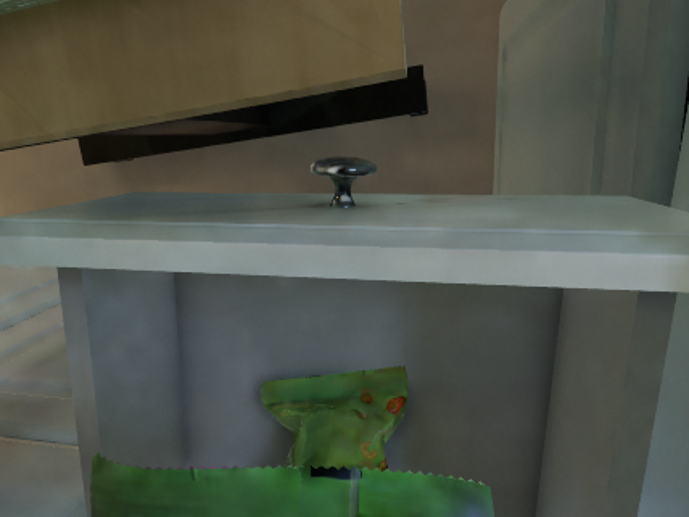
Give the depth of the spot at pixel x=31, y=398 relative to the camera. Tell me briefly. Looks like 46.4 centimetres.
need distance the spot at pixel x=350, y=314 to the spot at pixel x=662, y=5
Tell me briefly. Around 22.2 centimetres.
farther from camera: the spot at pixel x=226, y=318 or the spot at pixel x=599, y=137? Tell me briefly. The spot at pixel x=599, y=137.
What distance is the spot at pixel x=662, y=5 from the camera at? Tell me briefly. 31.1 centimetres.
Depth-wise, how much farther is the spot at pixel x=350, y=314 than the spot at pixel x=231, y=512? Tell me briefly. It's 20.3 centimetres farther away.
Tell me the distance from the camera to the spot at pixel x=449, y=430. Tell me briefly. Around 33.1 centimetres.
